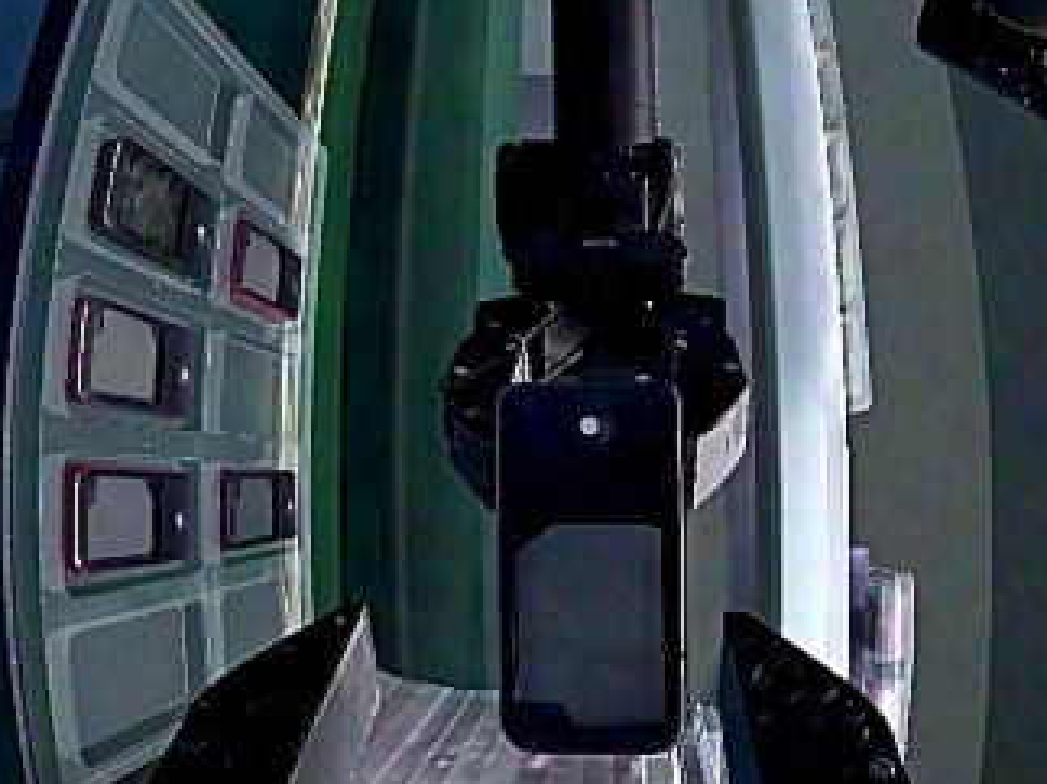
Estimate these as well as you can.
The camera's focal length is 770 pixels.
- Let me know whether the phone housing at pixel (578, 681) exceeds 2.9 cm in width.
A. Yes B. No
- A
- the depth at the phone housing at pixel (578, 681)?
A. 178.0 cm B. 41.8 cm C. 86.3 cm D. 20.3 cm
- D
